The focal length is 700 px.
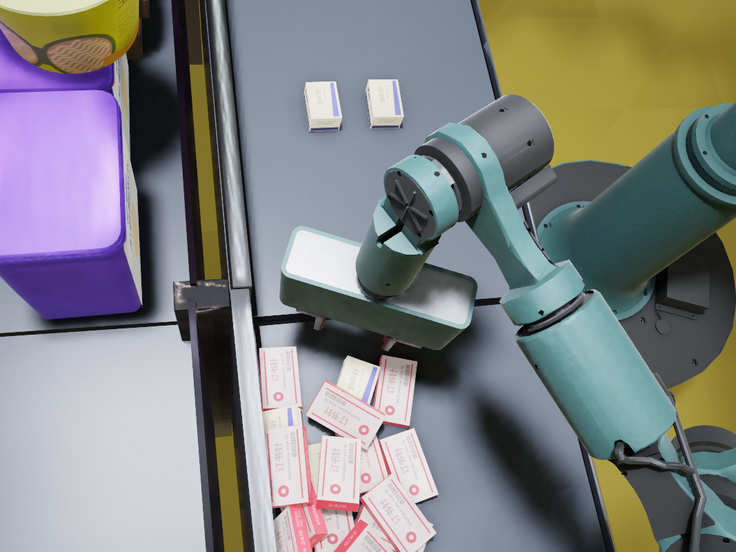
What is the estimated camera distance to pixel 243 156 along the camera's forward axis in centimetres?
80.3

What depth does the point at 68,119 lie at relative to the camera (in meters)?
0.57

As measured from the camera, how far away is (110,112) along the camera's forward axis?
0.58 meters

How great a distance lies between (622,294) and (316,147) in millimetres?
733

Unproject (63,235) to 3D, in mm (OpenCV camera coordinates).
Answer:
(-238, -32, 540)

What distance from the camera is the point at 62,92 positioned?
1.914 ft

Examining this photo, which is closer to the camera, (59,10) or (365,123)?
(59,10)

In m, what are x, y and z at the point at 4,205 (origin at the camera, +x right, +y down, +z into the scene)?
(-0.285, -0.056, 0.540)

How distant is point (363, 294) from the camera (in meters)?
0.55

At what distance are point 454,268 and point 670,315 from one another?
751 mm

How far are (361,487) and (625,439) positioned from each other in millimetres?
325

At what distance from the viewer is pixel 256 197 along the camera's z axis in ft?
2.58

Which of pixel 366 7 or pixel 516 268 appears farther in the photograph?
pixel 366 7

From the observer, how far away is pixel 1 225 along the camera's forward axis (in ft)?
1.75

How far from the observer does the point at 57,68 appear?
1.922 ft

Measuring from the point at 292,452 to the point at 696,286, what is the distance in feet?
3.32

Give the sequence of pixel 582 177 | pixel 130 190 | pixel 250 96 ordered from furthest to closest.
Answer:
pixel 582 177 → pixel 250 96 → pixel 130 190
